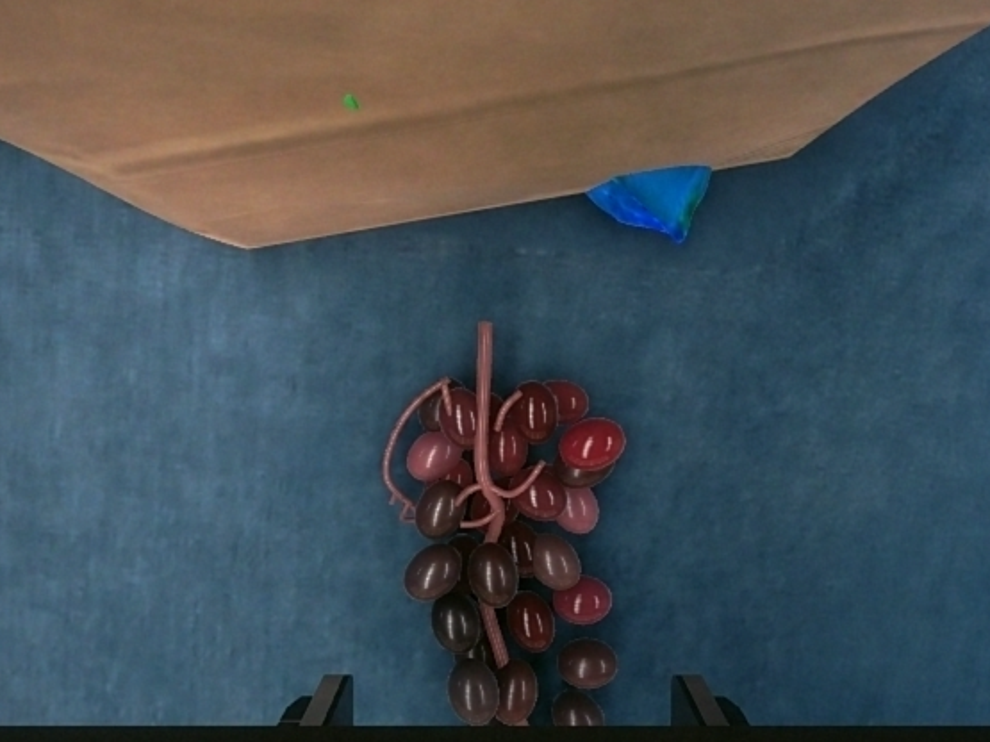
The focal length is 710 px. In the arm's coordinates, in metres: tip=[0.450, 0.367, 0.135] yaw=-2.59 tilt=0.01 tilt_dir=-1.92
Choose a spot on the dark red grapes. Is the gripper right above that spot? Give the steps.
Dark red grapes: pixel (477, 700)
Spot straight below the gripper: (507, 579)
Gap right in the image ≈ -0.011 m
Gap up in the image ≈ -0.023 m
Image right, in the arm's axes = (cos(yaw), sin(yaw)) = (cos(-2.59), sin(-2.59)) = (-0.852, -0.524)
Image up, in the arm's axes = (-sin(yaw), cos(yaw)) = (0.524, -0.852)
Move = gap right · image right + gap up · image up = -0.011 · (-0.852, -0.524) + (-0.023) · (0.524, -0.852) = (-0.003, 0.025) m
Goal = tip + move = (0.450, 0.367) + (-0.003, 0.025) = (0.447, 0.392) m
Distance to move = √((-0.003)² + 0.025²) = 0.025 m
Lined up (within 0.02 m)? 0.025 ≥ 0.02, so no
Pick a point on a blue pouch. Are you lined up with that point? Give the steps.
Blue pouch: pixel (637, 207)
Spot straight below the gripper: (507, 579)
Gap right in the image ≈ 0.045 m
Gap up in the image ≈ 0.139 m
Image right, in the arm's axes = (cos(yaw), sin(yaw)) = (cos(-2.59), sin(-2.59)) = (-0.852, -0.524)
Image up, in the arm's axes = (-sin(yaw), cos(yaw)) = (0.524, -0.852)
Move = gap right · image right + gap up · image up = 0.045 · (-0.852, -0.524) + 0.139 · (0.524, -0.852) = (0.034, -0.142) m
Goal = tip + move = (0.450, 0.367) + (0.034, -0.142) = (0.484, 0.225) m
Distance to move = √(0.034² + (-0.142)²) = 0.146 m
Lined up (within 0.02 m)? 0.146 ≥ 0.02, so no
